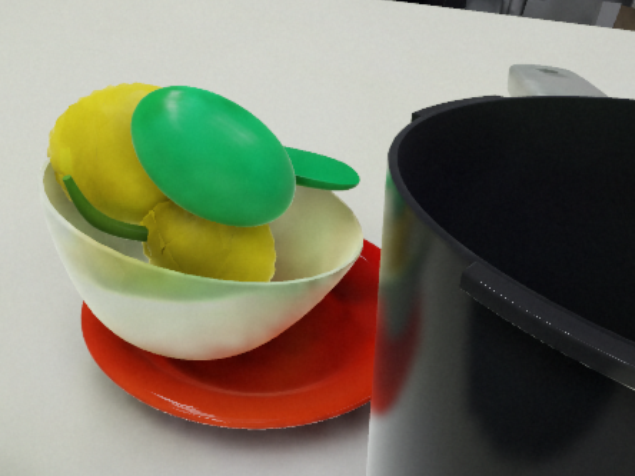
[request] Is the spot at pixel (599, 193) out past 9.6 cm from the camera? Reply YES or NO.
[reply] YES.
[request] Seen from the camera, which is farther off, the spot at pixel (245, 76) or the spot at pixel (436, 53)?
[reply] It would be the spot at pixel (436, 53).
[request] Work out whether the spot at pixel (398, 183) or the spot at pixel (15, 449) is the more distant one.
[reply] Probably the spot at pixel (15, 449).
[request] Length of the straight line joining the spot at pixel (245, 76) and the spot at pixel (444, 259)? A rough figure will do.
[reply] Straight line: 33 cm.
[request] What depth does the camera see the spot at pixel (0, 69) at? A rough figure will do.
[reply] 35 cm, roughly.
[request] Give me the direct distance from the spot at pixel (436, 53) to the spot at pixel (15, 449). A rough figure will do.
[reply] Estimated: 40 cm.
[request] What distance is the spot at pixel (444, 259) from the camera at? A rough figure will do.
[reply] Around 7 cm.
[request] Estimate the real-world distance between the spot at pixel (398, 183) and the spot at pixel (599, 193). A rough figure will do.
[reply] approx 9 cm
